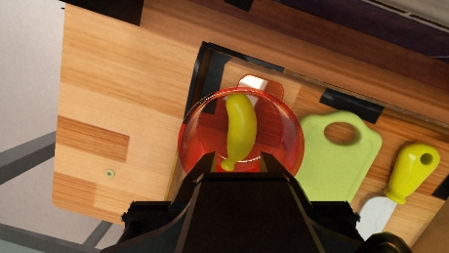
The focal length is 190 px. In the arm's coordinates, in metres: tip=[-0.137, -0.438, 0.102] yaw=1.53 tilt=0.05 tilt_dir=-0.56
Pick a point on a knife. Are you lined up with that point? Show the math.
Knife: pixel (419, 168)
Spot straight below the gripper: (237, 150)
Error right in the image ≈ 0.159 m
Error up in the image ≈ -0.021 m
Image right, in the arm's axes = (cos(yaw), sin(yaw)) = (cos(1.53), sin(1.53)) = (0.041, 0.999)
Image up, in the arm's axes = (-sin(yaw), cos(yaw)) = (-0.999, 0.041)
Move = error right × image right + error up × image up = 0.159 × (0.041, 0.999) + (-0.021) × (-0.999, 0.041) = (0.027, 0.158) m
Goal = tip + move = (-0.137, -0.438) + (0.027, 0.158) = (-0.110, -0.280) m
Distance to move = √(0.027² + 0.158²) = 0.160 m
Lined up (within 0.02 m)? 0.160 ≥ 0.02, so no
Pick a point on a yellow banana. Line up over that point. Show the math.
Yellow banana: pixel (246, 136)
Spot straight below the gripper: (237, 150)
Error right in the image ≈ 0.007 m
Error up in the image ≈ 0.012 m
Image right, in the arm's axes = (cos(yaw), sin(yaw)) = (cos(1.53), sin(1.53)) = (0.041, 0.999)
Image up, in the arm's axes = (-sin(yaw), cos(yaw)) = (-0.999, 0.041)
Move = error right × image right + error up × image up = 0.007 × (0.041, 0.999) + 0.012 × (-0.999, 0.041) = (-0.012, 0.007) m
Goal = tip + move = (-0.137, -0.438) + (-0.012, 0.007) = (-0.149, -0.431) m
Distance to move = √((-0.012)² + 0.007²) = 0.014 m
Lined up before moving (within 0.02 m)? 0.014 < 0.02, so yes
